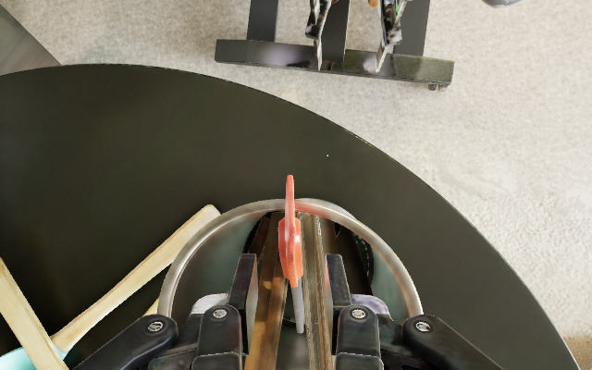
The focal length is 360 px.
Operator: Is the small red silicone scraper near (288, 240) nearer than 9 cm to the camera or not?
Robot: No
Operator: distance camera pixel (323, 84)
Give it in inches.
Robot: 43.2 in
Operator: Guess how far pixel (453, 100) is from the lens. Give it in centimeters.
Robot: 106.1 cm
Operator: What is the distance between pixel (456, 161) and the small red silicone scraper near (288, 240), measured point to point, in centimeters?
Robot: 103.7 cm
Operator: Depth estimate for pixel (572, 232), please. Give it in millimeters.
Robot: 1037 mm
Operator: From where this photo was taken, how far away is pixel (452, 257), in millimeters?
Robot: 340 mm
